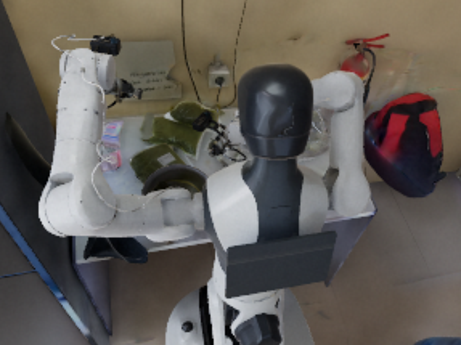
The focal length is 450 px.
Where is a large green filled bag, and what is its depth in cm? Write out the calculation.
Pixel: (166, 127)
Edge pixels: (143, 125), (197, 142)
Size in the image = √((197 − 143)² + (142 − 125)²) = 57 px
Real size ≈ 23.0 cm
Depth = focal length × real size ÷ size in the image = 450 × 23.0 ÷ 57 = 181.6 cm
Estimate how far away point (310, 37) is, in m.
1.78
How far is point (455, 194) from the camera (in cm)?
293.6
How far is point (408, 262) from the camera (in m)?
2.59
